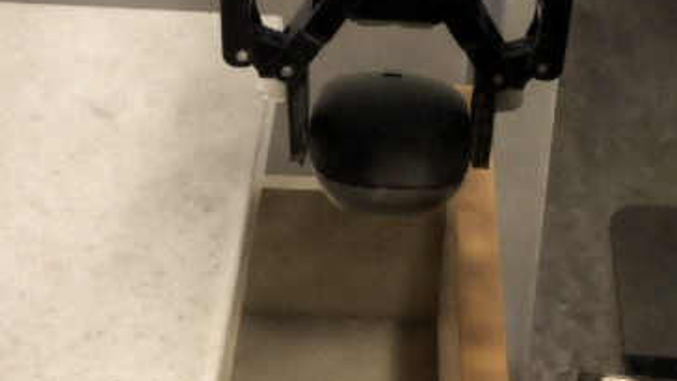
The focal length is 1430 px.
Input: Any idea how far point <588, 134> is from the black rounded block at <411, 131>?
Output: Approx. 172.4cm.
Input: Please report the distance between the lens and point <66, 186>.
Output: Approx. 59.9cm.
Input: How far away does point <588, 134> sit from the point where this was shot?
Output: Approx. 226.4cm.
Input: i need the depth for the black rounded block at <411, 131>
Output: Approx. 58.2cm.
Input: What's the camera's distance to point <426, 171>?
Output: Approx. 56.6cm.
